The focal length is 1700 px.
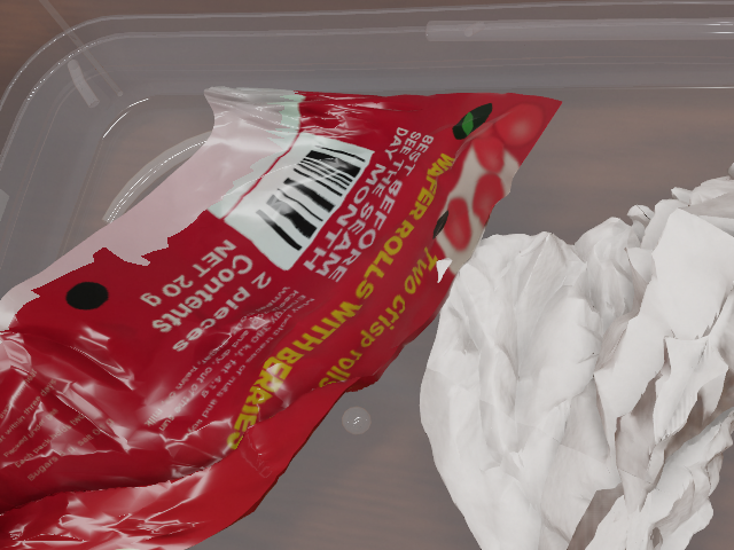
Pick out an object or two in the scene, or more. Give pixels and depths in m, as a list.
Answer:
- red snack wrapper (203, 340): 0.338 m

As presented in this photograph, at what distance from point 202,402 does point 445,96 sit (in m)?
0.08

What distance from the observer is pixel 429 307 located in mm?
318

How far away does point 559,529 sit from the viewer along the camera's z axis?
30.8 cm

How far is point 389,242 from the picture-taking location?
34.0 cm

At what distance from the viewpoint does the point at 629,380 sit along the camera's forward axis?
296mm

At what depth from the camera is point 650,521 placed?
0.29 metres

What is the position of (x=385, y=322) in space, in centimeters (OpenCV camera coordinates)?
(0.4, 0.9, 32.6)

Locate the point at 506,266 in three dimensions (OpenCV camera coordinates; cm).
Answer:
(2.7, -0.2, 32.4)

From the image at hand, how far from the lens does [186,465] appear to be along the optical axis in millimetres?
330

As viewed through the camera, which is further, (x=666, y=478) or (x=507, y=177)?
(x=507, y=177)

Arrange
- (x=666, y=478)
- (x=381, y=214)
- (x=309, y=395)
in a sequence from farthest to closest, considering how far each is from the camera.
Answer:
1. (x=381, y=214)
2. (x=309, y=395)
3. (x=666, y=478)

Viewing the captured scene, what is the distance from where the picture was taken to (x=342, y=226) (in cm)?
35.1

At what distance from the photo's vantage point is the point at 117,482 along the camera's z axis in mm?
326

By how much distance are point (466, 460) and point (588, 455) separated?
1.02 inches

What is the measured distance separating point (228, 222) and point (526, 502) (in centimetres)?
8.7

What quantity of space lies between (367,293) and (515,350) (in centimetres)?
3.2

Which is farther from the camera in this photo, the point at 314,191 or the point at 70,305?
the point at 314,191
